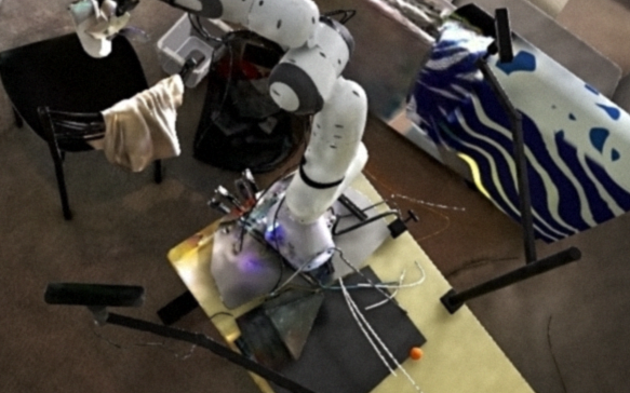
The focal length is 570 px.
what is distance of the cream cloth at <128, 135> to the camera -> 163 cm
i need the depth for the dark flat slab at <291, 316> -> 162 cm
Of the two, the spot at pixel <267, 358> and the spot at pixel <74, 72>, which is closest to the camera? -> The spot at pixel <267, 358>
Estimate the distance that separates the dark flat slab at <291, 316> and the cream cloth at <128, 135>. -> 70 cm
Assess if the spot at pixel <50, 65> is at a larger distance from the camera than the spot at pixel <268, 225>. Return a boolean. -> True
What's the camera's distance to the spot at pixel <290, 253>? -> 164 cm
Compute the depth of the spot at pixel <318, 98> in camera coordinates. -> 111 cm
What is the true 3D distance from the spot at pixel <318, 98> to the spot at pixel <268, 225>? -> 62 cm
